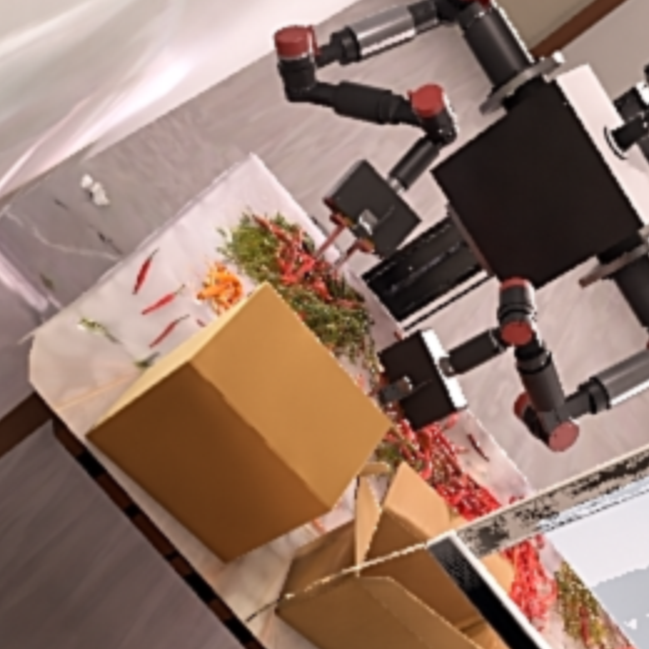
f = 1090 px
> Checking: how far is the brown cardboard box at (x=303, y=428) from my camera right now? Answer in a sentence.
I'd estimate 4.4ft.
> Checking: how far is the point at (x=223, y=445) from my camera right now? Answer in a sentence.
I'd estimate 4.4ft.
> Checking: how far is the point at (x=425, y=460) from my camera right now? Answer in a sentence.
I'd estimate 6.1ft.
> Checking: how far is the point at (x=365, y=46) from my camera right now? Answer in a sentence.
I'd estimate 6.4ft.
